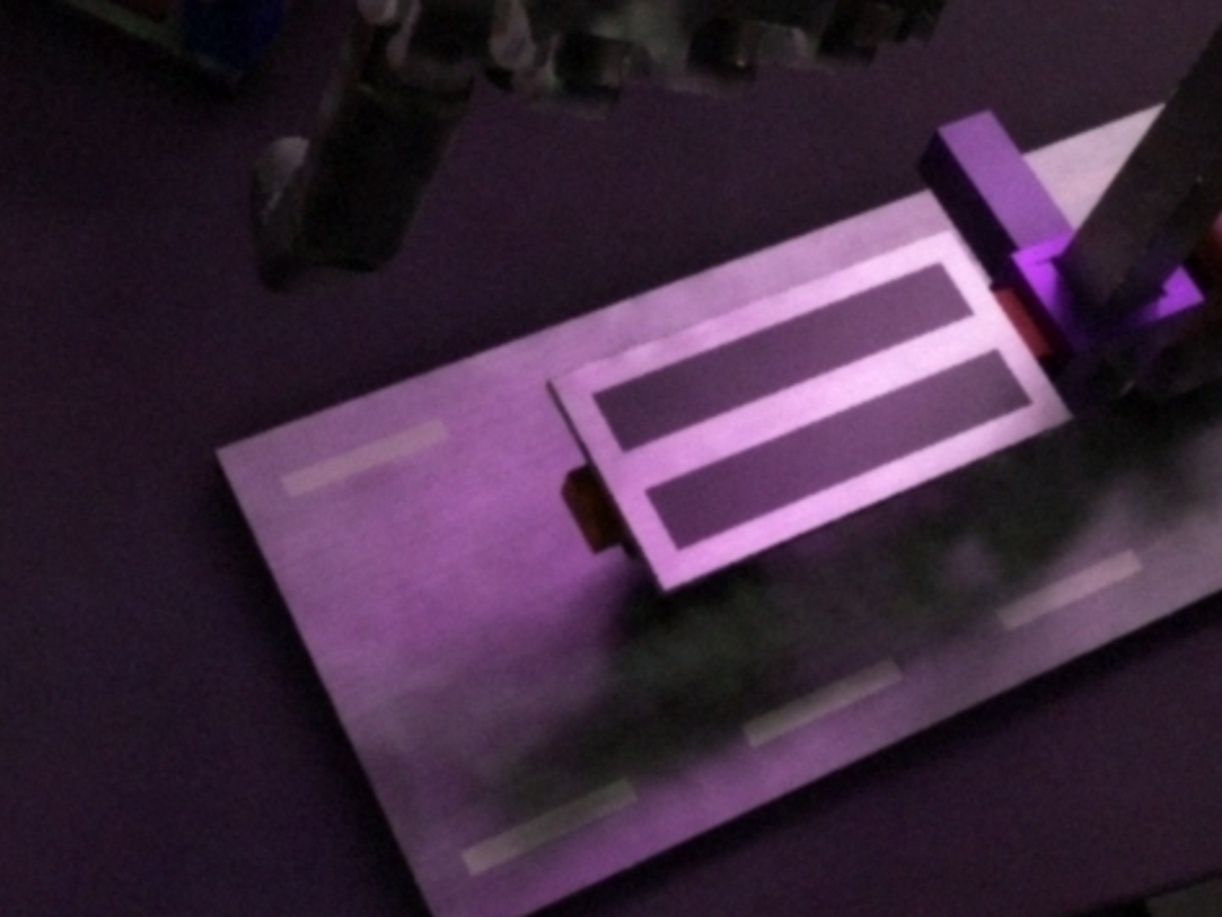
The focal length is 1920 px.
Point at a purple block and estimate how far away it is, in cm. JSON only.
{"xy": [972, 154], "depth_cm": 39.6}
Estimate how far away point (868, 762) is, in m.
0.39
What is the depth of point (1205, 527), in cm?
41.5
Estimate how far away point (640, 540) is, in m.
0.34
